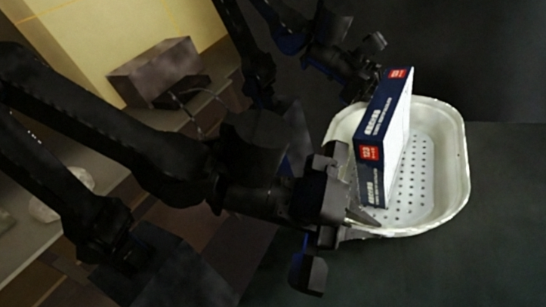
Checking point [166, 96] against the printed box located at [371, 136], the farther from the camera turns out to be point [166, 96].
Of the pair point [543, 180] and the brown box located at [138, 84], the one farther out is the brown box located at [138, 84].
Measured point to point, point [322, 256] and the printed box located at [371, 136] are 20 cm apart.
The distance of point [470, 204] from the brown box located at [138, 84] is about 117 cm.
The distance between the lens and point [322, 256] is 39 cm.
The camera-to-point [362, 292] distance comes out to 34 cm.
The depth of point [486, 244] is 33 cm.
